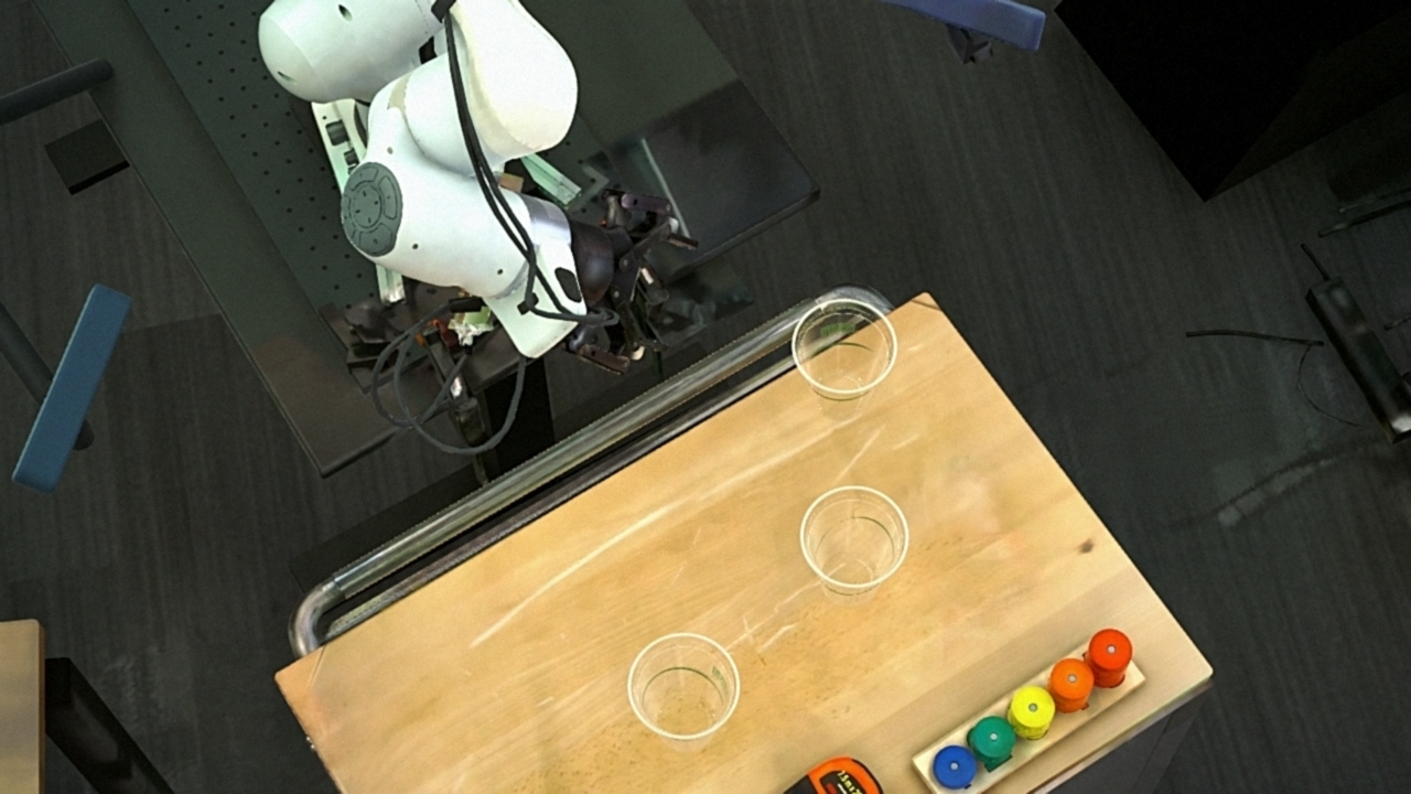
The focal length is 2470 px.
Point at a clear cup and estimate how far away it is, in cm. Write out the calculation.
Pixel: (847, 356)
Edges: (811, 396), (871, 305)
Size in pixels = √((871 - 811)² + (396 - 305)²) = 109 px
Real size ≈ 10.4 cm
Distance from the camera = focal length · real size / size in pixels = 2470 · 10.4 / 109 = 235.7 cm
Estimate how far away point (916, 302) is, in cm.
235.0
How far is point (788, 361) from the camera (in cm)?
239.9
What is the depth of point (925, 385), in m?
2.314
